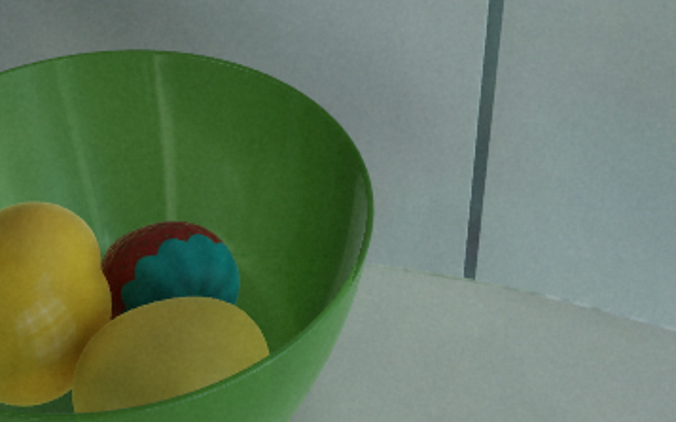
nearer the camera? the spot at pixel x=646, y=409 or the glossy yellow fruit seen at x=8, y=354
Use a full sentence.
Measured from the camera, the closer of the spot at pixel x=646, y=409 and the glossy yellow fruit seen at x=8, y=354 is the glossy yellow fruit seen at x=8, y=354.
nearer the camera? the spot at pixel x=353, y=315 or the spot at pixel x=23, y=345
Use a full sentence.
Measured from the camera, the closer of the spot at pixel x=353, y=315 and the spot at pixel x=23, y=345 is the spot at pixel x=23, y=345.
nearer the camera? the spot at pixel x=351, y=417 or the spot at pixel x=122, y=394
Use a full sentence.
Measured from the camera, the closer of the spot at pixel x=351, y=417 and the spot at pixel x=122, y=394 is the spot at pixel x=122, y=394.
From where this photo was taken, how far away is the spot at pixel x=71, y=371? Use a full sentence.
Along the camera's viewing axis, the spot at pixel x=71, y=371 is 0.344m out.
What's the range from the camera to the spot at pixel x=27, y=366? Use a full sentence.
By my estimate, the spot at pixel x=27, y=366 is 0.331m from the camera.
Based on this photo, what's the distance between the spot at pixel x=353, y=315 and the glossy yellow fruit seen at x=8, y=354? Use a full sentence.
The Euclidean distance from the spot at pixel x=353, y=315 to the glossy yellow fruit seen at x=8, y=354 measures 0.129m.
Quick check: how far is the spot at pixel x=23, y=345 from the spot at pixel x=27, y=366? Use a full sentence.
The estimated distance from the spot at pixel x=27, y=366 to the spot at pixel x=23, y=345 is 0.007m.
